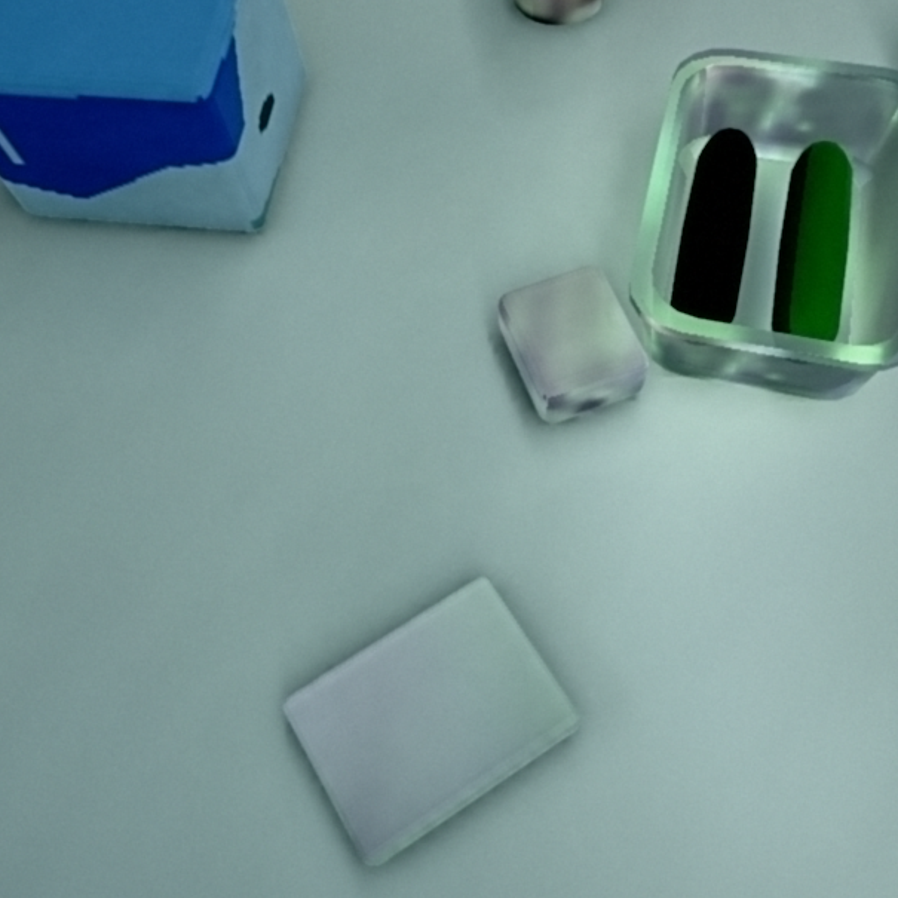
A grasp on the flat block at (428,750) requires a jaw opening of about 0.105 metres.
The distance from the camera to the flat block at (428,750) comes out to 0.365 metres.
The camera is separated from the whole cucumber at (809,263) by 0.441 metres.
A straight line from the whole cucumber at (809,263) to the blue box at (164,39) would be 0.338 metres long.
